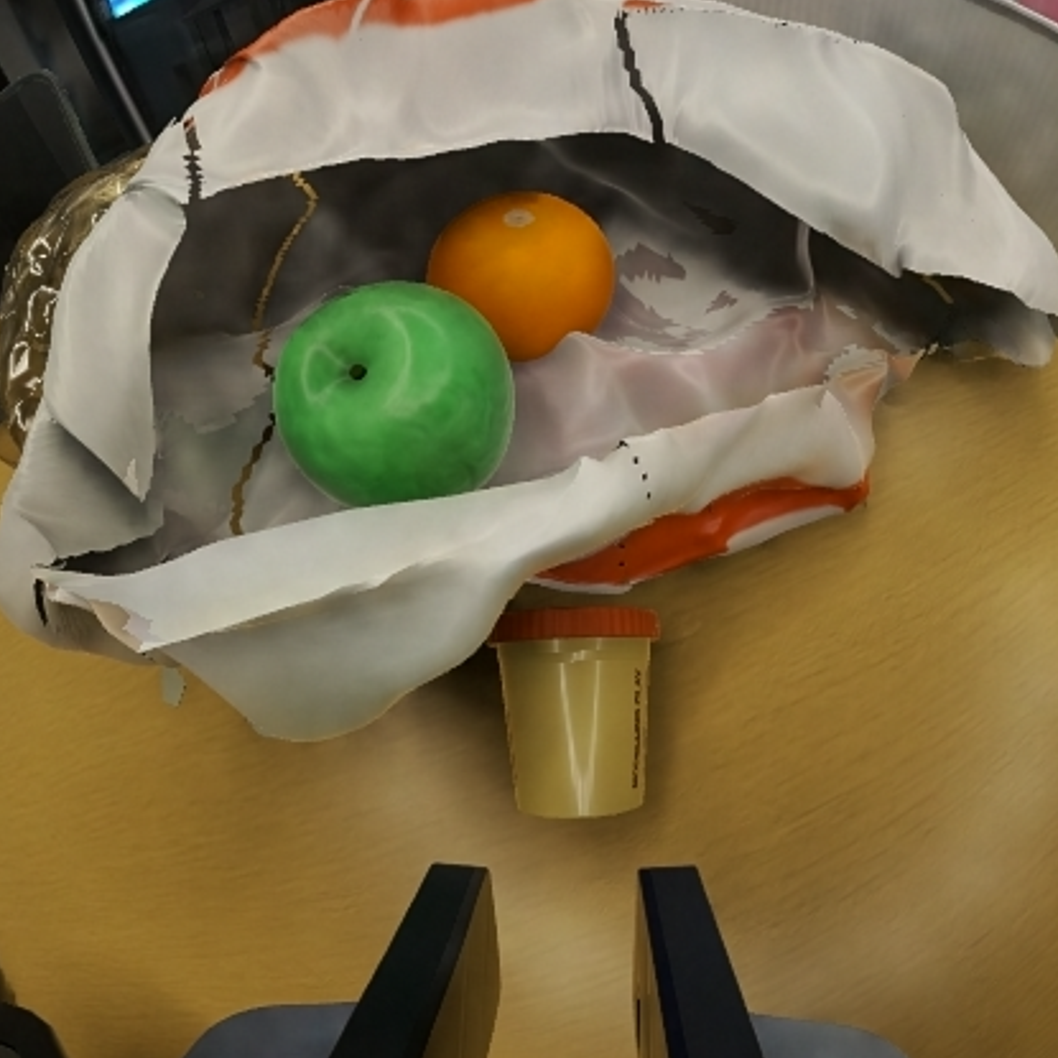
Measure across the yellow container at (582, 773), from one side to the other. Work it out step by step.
Actual span ≈ 3.8 cm
Edges: (507, 727), (647, 727)
Span in the image = 647 - 507 = 140 px
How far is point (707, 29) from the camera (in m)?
0.166
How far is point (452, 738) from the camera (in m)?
0.180
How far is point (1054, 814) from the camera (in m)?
0.157
